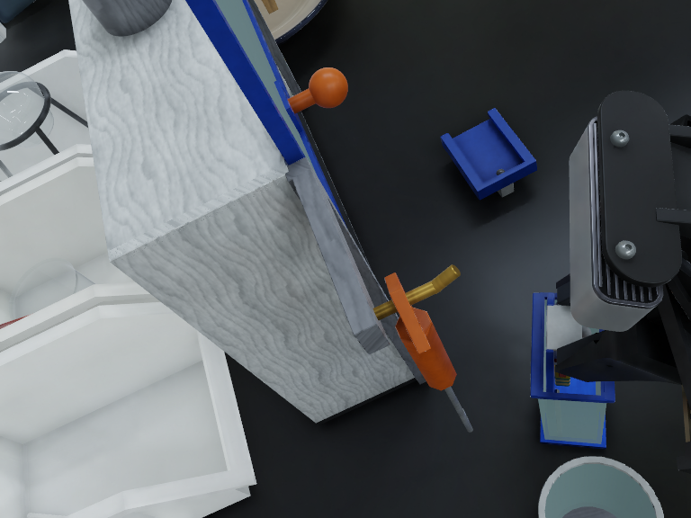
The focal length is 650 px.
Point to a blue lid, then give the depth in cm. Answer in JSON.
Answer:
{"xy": [495, 168], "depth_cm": 53.7}

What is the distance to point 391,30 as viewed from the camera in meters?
0.687

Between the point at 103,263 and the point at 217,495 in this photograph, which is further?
the point at 103,263

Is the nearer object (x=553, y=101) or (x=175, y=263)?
(x=175, y=263)

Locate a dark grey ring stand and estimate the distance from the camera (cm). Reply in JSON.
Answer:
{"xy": [37, 122], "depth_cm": 58.2}

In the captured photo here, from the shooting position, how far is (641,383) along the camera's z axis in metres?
0.444

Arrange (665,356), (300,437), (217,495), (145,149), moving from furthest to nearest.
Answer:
(300,437), (217,495), (145,149), (665,356)

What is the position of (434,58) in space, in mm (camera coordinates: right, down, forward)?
(89, -201, 648)

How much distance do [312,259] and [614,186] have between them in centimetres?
15.2

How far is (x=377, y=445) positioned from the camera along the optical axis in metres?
0.479

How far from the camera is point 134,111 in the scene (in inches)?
12.52

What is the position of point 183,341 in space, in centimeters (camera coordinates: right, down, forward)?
(-13.2, 6.7, 52.6)

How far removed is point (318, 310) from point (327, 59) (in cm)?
41.0

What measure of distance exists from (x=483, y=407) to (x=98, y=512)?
266 mm

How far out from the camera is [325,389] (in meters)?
0.451

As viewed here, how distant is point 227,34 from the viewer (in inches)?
8.43

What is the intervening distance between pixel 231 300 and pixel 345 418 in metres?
0.205

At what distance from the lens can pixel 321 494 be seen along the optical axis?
1.554 feet

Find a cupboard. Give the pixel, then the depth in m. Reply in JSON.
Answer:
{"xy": [172, 101], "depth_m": 0.313}

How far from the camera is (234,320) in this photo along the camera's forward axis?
343mm
